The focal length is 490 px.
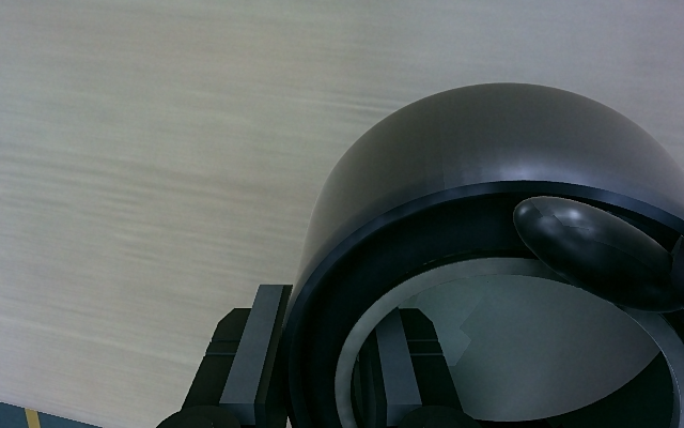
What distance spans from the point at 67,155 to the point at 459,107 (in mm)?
181

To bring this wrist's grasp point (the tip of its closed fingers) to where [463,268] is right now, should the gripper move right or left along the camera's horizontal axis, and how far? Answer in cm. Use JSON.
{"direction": "right", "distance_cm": 2.2}

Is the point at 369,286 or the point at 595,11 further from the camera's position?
the point at 595,11

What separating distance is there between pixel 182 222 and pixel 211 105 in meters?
0.054

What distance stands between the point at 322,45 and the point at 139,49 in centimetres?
7.2

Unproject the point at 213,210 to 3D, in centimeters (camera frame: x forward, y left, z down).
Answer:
(20.7, 5.4, -0.2)

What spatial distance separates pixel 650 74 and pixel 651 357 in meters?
0.088

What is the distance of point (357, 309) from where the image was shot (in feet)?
0.273

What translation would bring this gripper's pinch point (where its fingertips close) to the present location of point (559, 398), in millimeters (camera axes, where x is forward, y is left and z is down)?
(31, -62, 23)

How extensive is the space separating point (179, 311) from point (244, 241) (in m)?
0.053

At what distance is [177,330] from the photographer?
23.5cm

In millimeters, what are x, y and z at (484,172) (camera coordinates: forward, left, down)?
(70, -20, -6)

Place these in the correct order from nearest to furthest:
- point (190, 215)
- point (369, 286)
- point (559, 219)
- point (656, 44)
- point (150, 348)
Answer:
point (559, 219) < point (369, 286) < point (656, 44) < point (190, 215) < point (150, 348)

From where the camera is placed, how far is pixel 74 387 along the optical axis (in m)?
0.266

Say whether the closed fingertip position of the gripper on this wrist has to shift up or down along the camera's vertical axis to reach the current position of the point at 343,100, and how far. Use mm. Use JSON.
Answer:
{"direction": "up", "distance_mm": 67}

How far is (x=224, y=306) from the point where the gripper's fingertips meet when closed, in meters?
0.132

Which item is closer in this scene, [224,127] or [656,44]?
[656,44]

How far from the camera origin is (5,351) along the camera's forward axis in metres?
0.267

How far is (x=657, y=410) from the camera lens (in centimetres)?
11.1

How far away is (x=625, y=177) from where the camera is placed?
0.229 feet

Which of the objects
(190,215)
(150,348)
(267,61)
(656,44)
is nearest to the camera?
(656,44)

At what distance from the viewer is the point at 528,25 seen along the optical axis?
15.7 centimetres

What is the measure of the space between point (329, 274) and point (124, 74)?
0.153 meters

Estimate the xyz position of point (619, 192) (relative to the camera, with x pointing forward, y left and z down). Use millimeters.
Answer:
(66, -37, -3)

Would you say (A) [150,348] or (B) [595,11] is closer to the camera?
(B) [595,11]

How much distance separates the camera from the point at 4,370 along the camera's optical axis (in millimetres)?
273

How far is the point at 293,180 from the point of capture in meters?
0.194
